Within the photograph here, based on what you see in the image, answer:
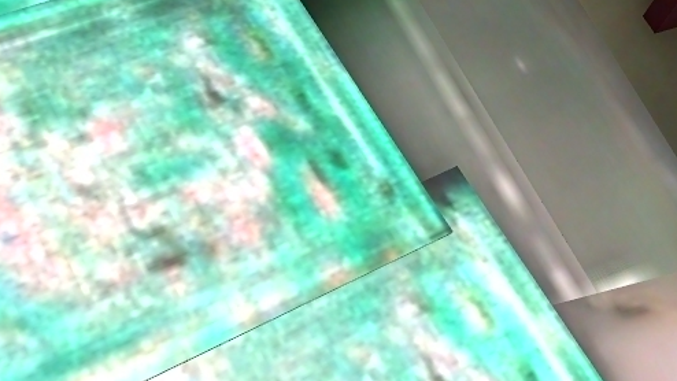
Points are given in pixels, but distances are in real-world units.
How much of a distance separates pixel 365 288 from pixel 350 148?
0.024m

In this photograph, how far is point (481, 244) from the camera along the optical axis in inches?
5.64

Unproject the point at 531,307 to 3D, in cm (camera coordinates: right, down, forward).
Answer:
(2.9, 1.8, 14.0)

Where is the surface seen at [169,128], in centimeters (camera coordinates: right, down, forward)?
(-2.6, -1.0, 14.4)

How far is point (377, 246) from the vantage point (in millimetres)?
140

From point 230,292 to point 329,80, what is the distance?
0.041 metres

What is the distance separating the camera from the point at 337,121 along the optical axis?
15.0cm

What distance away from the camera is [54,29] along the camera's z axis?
15.0 cm

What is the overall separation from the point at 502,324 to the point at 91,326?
0.058 m

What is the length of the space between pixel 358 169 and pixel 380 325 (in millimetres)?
26

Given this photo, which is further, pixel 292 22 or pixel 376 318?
pixel 292 22

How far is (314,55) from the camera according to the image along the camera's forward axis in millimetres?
155

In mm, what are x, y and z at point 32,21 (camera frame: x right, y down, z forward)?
(-48, -27, 150)

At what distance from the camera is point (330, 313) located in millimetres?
134

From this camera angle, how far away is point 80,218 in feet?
0.440

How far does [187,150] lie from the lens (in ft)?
0.468

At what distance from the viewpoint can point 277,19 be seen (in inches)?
6.22

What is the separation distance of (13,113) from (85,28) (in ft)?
0.063
